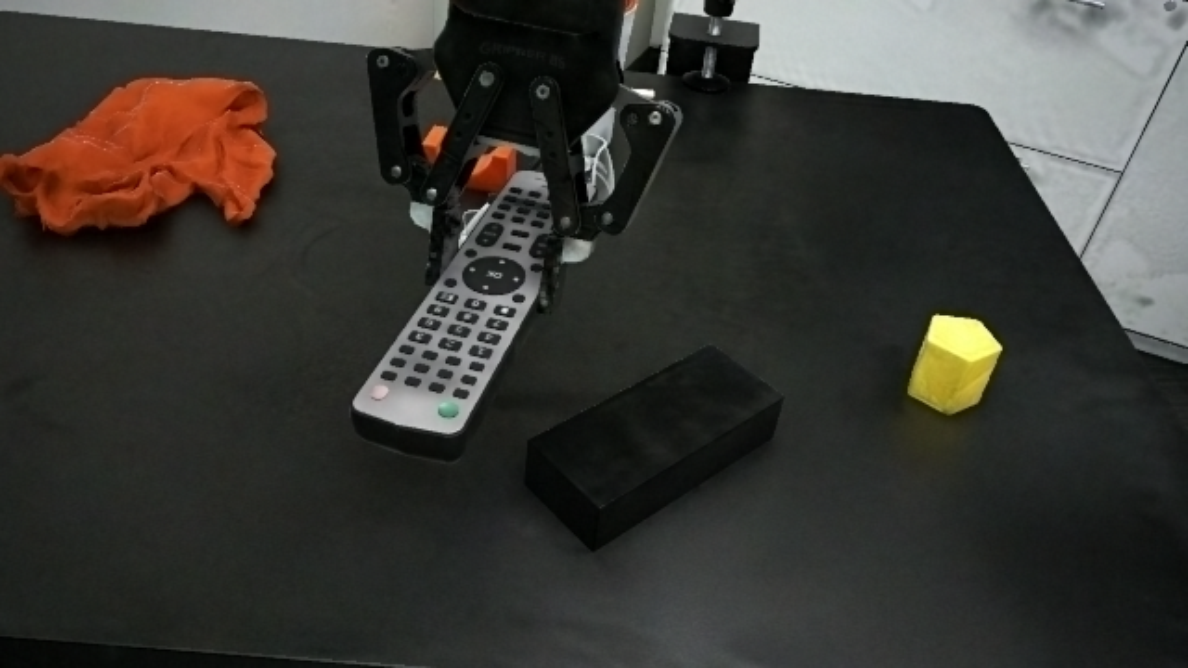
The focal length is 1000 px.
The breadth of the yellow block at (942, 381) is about 4.2 centimeters.
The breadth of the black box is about 5.9 centimeters.
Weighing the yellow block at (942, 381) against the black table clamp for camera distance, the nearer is the yellow block.
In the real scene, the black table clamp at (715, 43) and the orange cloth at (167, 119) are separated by 42.6 centimeters, point to point.
